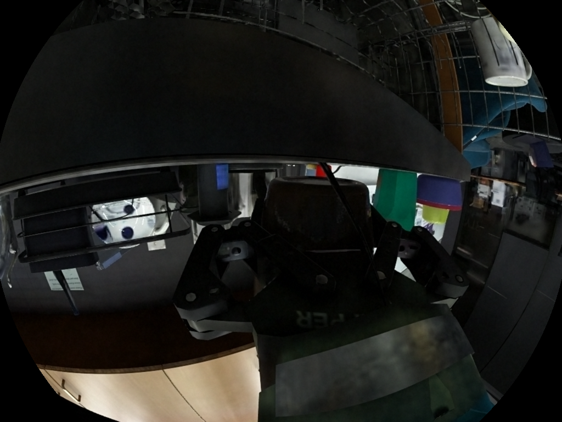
### Estimate depth: the dishwasher rack at <303, 20>. Give it in inches. Round it. Tell me briefly.
It's roughly 6 in from the lens.

### Of the two, the surface at <344, 227> and the dark grey cylinder at <215, 195>, which one is farther back? Tell me briefly.
I think the dark grey cylinder at <215, 195>.

### From this vantage point, how far off is the surface at <421, 181>, in inches? Round it. Tell me briefly.
That's 13 in.

### Which is further off, the surface at <287, 199> or the surface at <446, 148>? Tell me briefly.
The surface at <446, 148> is further.

### Tell me the distance from the viewpoint to the surface at <208, 297>. Give it in inches. Round it. Tell me briefly.
Close to 3 in.

### From the surface at <208, 297>, how far is the surface at <446, 148>, in inches? Round it. Tell me briefly.
I'd say 9 in.

### Let me know the depth of the surface at <367, 54>. Give it in inches. Round it. Tell me briefly.
It's about 14 in away.

### What's the straight distance from the dishwasher rack at <303, 20> over to the surface at <344, 227>, in inches? Round it. Tell me briefly.
It comes to 8 in.

